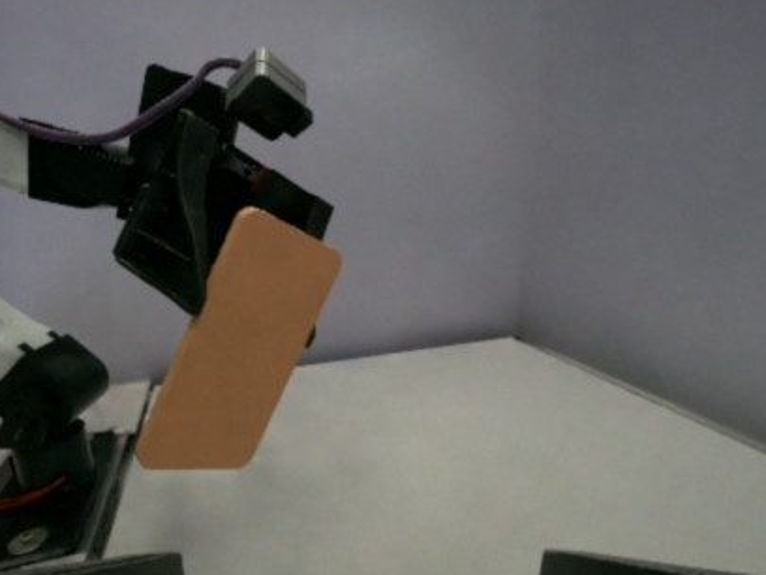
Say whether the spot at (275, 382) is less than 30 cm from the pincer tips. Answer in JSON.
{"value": true}
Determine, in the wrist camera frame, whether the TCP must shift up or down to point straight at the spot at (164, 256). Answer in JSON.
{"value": "up"}
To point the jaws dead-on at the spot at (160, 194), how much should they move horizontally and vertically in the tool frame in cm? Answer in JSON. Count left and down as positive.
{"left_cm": 12.3, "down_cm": -7.6}
